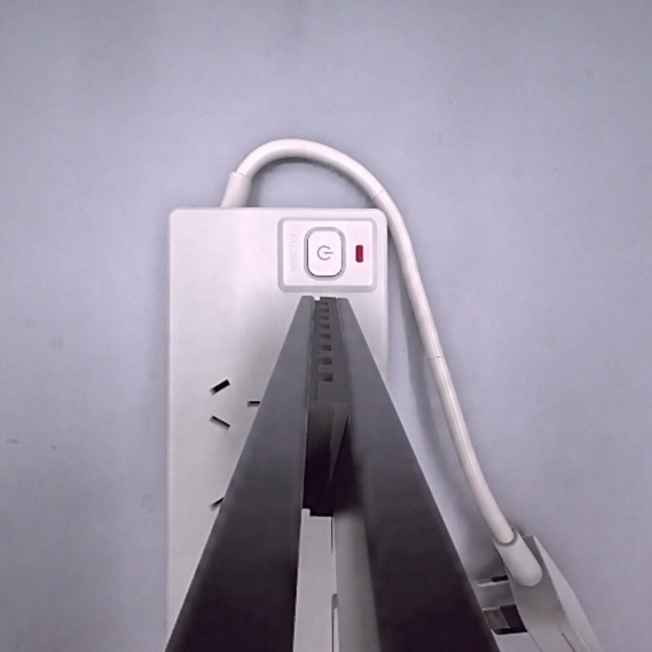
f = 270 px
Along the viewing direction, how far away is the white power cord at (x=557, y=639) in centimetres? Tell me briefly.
Roughly 9.9 centimetres.

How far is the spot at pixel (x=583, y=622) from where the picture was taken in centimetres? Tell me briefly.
The spot at pixel (x=583, y=622) sits about 10.9 centimetres away.

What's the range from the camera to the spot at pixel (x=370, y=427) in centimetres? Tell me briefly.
Close to 3.0 centimetres.

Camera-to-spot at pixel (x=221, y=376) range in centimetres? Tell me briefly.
The depth is 10.3 centimetres.

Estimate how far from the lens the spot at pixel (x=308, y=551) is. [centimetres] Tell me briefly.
Around 10.5 centimetres.

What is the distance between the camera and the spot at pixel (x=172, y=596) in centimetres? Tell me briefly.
The depth is 10.1 centimetres.

